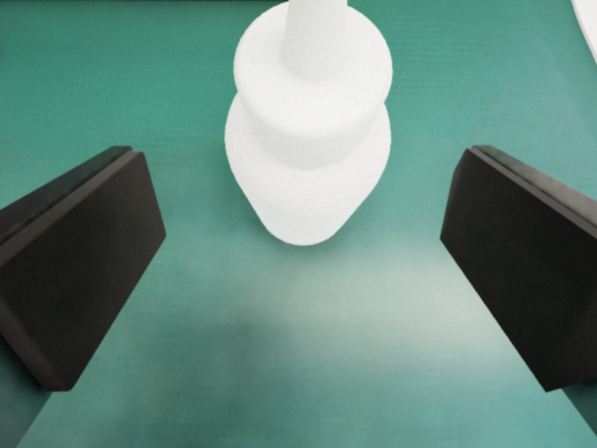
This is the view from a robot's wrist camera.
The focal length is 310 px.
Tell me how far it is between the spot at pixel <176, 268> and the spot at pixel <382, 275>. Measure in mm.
84
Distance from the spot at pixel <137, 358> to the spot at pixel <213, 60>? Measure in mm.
131
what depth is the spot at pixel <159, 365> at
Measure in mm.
119
